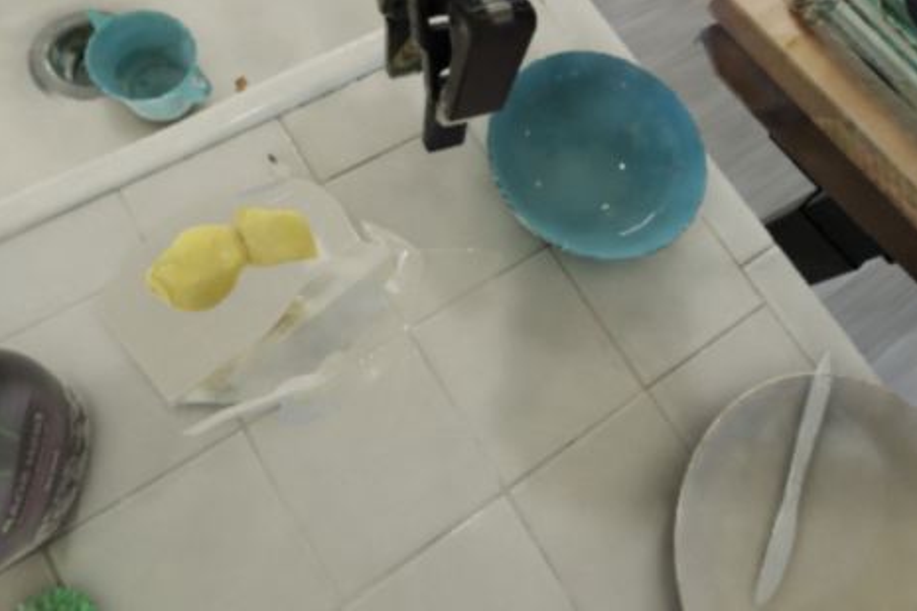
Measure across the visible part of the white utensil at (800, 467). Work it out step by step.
Actual size ~ 15.2 cm
Opposite edges: (764, 602), (831, 354)
Size in the image = sqrt((831 - 764)**2 + (602 - 354)**2) = 257 px
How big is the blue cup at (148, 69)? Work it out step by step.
Actual size ~ 10.1 cm
Opposite edges: (148, 10), (148, 120)
Size in the image = 120 - 10 = 110 px
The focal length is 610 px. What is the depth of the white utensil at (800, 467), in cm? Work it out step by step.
Depth = focal length * actual size / size in the image = 610 * 15.2 / 257 = 36.1 cm
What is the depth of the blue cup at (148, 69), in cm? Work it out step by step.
Depth = focal length * actual size / size in the image = 610 * 10.1 / 110 = 56.0 cm
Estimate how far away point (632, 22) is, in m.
1.65
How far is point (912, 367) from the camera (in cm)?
145.8
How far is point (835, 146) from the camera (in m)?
0.67
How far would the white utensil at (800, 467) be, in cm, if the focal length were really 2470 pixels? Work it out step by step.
Depth = focal length * actual size / size in the image = 2470 * 15.2 / 257 = 146.1 cm
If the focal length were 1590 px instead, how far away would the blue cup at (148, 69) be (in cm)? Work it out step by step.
Depth = focal length * actual size / size in the image = 1590 * 10.1 / 110 = 146.0 cm
